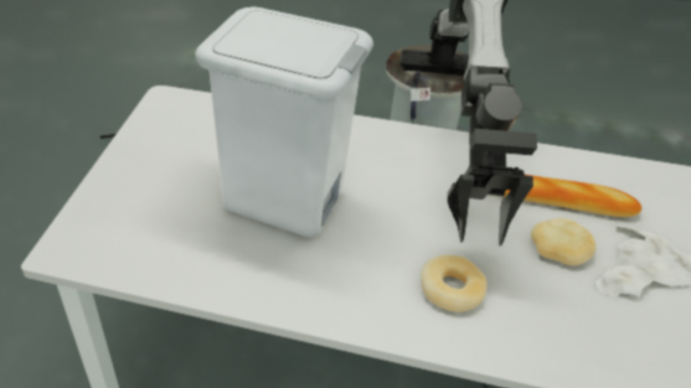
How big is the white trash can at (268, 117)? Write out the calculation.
True span ≈ 37.0 cm
Edge pixels: (248, 216), (291, 15)
Span in the image = √((291 - 248)² + (216 - 15)²) = 206 px
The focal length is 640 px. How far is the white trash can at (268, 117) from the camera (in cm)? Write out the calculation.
Distance from the camera = focal length · true span / span in the image = 640 · 37.0 / 206 = 115.0 cm
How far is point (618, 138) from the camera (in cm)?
257.9
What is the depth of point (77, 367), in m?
1.806
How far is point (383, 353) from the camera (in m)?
0.976
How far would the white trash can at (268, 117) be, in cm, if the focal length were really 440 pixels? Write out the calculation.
Distance from the camera = focal length · true span / span in the image = 440 · 37.0 / 206 = 79.0 cm
